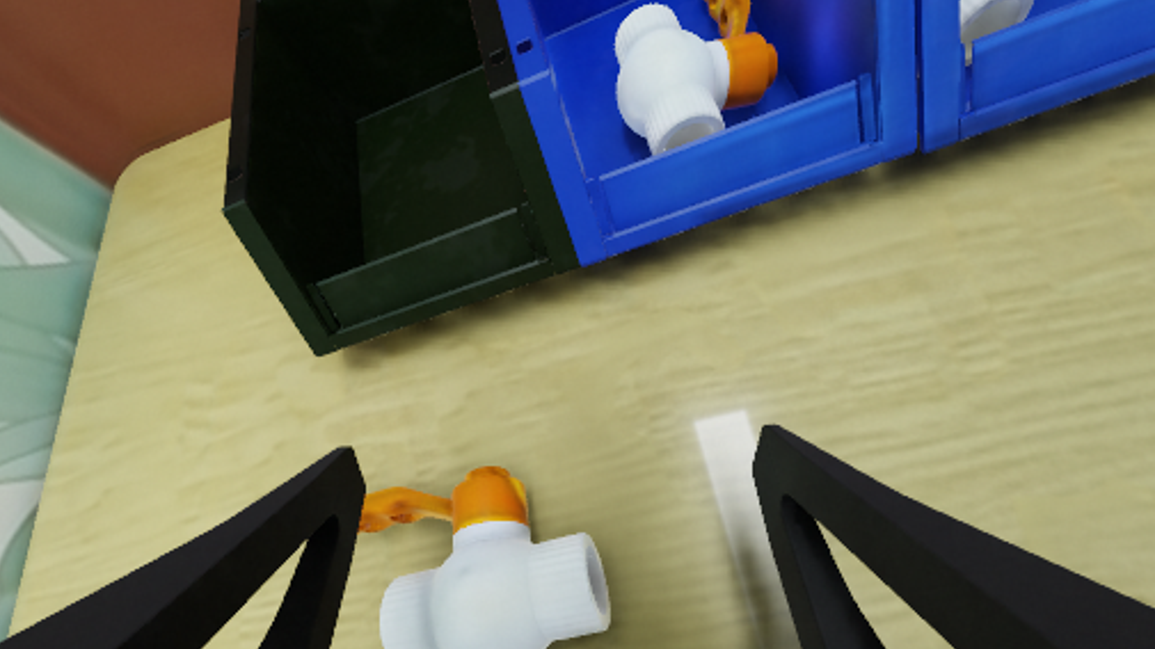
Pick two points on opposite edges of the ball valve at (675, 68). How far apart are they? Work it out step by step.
Actual size ≈ 7.5 cm
Edge pixels: (620, 113), (750, 9)
Apparent size = √((750 - 620)² + (113 - 9)²) = 166 px
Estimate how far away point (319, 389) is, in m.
0.248
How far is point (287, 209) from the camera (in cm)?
21.4
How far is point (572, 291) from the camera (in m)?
0.226
